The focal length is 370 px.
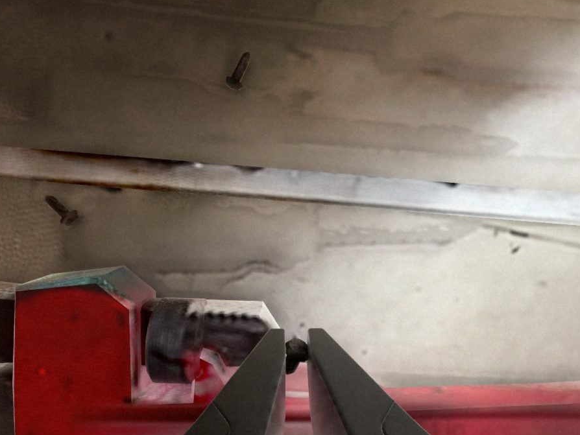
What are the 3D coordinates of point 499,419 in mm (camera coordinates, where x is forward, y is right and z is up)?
(132, 73, -71)

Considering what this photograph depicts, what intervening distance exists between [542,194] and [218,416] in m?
0.14

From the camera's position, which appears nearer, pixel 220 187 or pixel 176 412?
pixel 176 412

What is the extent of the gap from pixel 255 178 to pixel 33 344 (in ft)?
0.31

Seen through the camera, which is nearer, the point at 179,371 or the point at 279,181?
the point at 179,371

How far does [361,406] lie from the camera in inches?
2.51

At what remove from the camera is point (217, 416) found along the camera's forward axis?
0.199 ft

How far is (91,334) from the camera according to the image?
12.0 centimetres

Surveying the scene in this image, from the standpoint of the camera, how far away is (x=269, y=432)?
2.46 inches

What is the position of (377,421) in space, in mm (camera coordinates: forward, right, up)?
(60, 14, -33)

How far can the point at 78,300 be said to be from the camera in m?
0.12

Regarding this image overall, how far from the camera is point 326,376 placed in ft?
0.24

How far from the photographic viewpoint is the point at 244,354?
0.13m

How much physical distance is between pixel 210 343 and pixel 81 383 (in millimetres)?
43

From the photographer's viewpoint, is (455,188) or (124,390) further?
(455,188)

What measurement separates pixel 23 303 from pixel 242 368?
89 mm

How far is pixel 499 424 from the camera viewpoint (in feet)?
0.43
